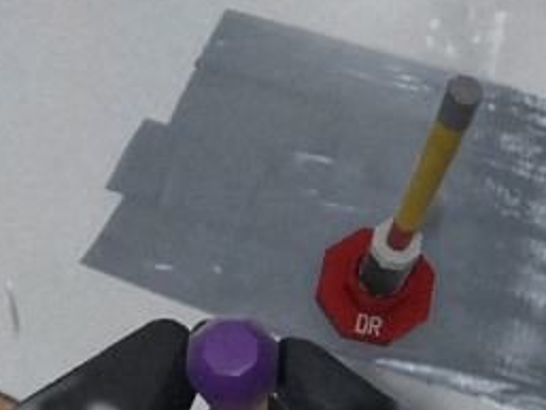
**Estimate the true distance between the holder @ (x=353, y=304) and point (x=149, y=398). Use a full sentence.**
The actual distance between the holder @ (x=353, y=304) and point (x=149, y=398) is close to 24.2 centimeters.

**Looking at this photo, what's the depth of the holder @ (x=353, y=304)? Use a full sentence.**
In this image, the depth of the holder @ (x=353, y=304) is roughly 32.0 centimeters.

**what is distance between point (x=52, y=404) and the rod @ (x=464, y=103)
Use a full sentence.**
In the real scene, point (x=52, y=404) and the rod @ (x=464, y=103) are separated by 13.5 centimeters, point to point.

